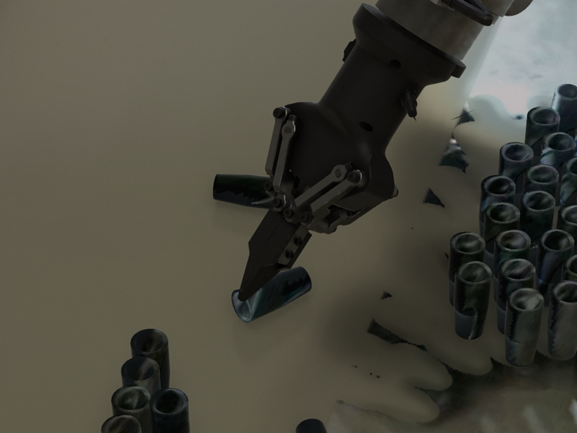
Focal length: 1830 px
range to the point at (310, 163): 111.7 centimeters
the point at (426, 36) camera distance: 106.7 centimeters
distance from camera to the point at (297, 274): 124.5 centimeters
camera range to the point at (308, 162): 111.8 centimeters
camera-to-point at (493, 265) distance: 123.1 centimeters
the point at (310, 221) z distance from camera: 110.8 centimeters
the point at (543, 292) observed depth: 123.8 centimeters
